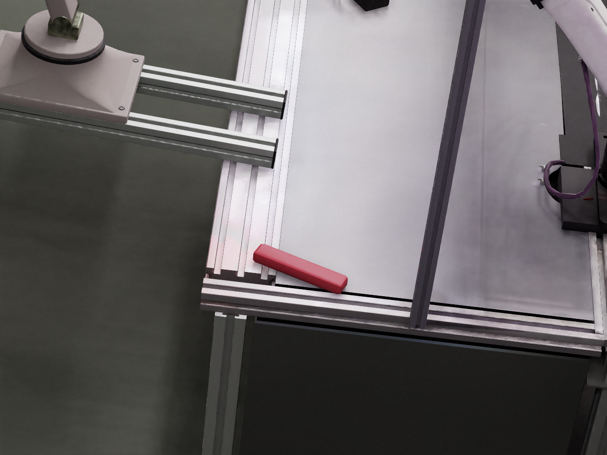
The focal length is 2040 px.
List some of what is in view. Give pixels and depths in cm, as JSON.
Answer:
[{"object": "red case", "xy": [306, 271], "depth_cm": 256.6}]

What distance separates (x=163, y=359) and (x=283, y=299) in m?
1.276

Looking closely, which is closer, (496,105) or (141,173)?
(496,105)

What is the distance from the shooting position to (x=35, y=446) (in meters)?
3.590

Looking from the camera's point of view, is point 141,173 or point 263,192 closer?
point 263,192

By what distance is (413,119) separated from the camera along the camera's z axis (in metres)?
2.869

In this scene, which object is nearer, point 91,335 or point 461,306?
point 461,306

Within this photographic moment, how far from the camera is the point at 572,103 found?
2.933m

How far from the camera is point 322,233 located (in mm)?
2654

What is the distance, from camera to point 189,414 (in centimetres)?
368.8

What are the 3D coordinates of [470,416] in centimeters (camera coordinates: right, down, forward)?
(21.6, 24.5, 263.9)

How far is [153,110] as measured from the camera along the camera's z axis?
14.396 ft

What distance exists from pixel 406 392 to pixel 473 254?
0.201 m

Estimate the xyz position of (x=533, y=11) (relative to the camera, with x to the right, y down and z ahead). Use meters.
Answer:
(0.351, -0.330, 3.115)

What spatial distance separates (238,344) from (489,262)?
0.342 meters

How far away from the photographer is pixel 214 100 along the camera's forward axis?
2832 millimetres

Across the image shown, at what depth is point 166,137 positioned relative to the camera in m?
2.737

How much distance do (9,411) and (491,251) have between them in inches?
50.79
